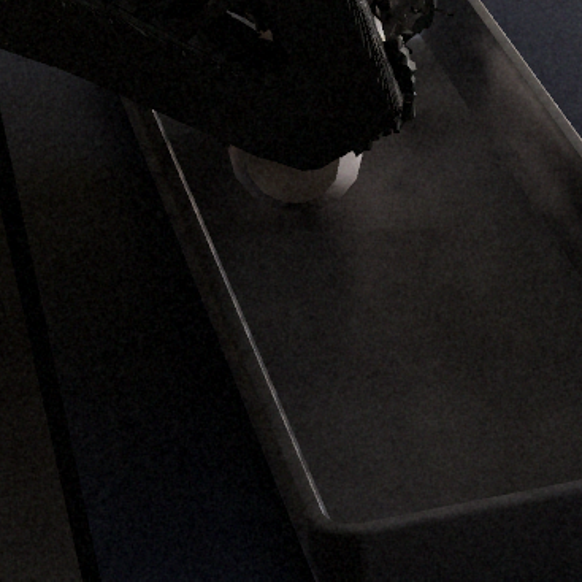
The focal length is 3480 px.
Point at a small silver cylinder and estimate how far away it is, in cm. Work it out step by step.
Pixel: (286, 184)
Edge pixels: (236, 176), (353, 183)
Size in pixels = sqrt((353 - 236)^2 + (183 - 176)^2) = 117 px
Real size ≈ 1.4 cm
Distance from the camera = focal length * real size / size in pixels = 3480 * 1.4 / 117 = 41.6 cm
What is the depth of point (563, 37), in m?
0.47
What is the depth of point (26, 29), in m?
0.40
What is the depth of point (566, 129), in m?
0.41
